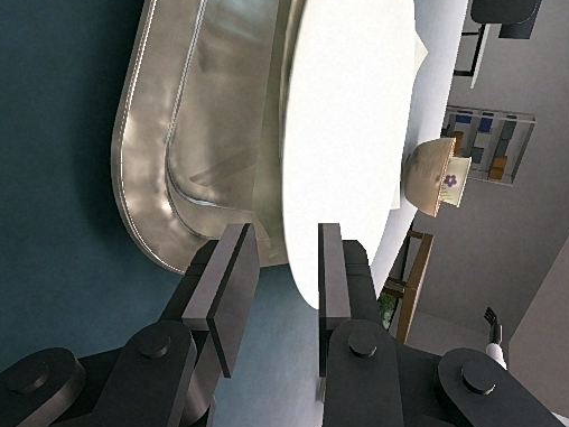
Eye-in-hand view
Tell me whether the jaws would still fall short of the beige bowl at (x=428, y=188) once pushed 20 centimetres along their axis. (Y/N)
Answer:
Y
What distance is the surface at (x=129, y=29) from the robot's fingertips (centimetres)?
Answer:
approximately 7 centimetres
lateral delta fingertips to the beige bowl
In centimetres, please.
Answer:
right by 16 centimetres
